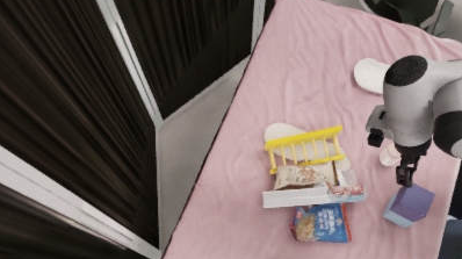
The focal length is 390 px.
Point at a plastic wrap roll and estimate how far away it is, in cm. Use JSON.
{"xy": [340, 192], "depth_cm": 107.8}
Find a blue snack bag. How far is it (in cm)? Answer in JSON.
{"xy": [331, 228], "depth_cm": 108.4}
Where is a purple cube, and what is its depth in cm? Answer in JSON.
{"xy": [409, 207], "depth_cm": 98.7}
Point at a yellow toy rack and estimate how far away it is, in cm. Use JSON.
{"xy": [279, 142], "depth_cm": 109.4}
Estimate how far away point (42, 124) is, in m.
0.73
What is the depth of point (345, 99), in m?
1.24
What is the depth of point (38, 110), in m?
0.72
